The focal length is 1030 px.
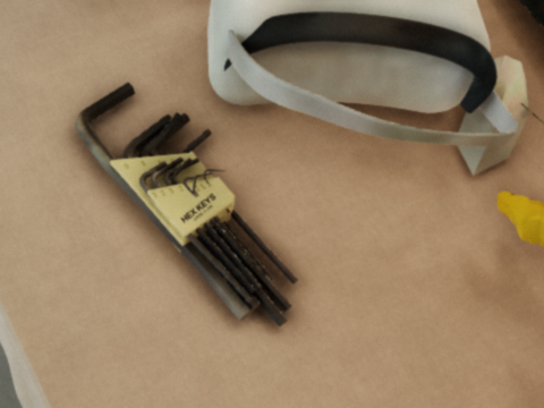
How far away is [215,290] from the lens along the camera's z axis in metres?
0.636

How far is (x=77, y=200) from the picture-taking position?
665mm

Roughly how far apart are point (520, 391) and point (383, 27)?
240 millimetres

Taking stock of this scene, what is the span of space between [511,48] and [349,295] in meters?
0.245

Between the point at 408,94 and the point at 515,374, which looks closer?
the point at 515,374

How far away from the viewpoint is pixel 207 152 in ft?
2.280

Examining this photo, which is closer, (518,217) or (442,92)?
(518,217)

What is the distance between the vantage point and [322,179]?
696 millimetres

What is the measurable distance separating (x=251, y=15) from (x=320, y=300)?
18.6 cm

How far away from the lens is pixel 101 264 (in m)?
0.645

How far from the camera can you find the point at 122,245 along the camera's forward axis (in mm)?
654

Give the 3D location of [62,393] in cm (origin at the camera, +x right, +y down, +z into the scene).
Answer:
(-12.3, 11.1, 60.2)

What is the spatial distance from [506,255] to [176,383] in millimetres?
235

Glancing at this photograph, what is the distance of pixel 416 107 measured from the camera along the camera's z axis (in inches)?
27.88

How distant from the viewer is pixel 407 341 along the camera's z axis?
64.5 cm

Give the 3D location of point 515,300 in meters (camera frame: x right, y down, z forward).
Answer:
(0.157, 0.062, 0.669)

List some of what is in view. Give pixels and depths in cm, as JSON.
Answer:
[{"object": "white vr headset", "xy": [414, 64], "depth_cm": 67.4}]
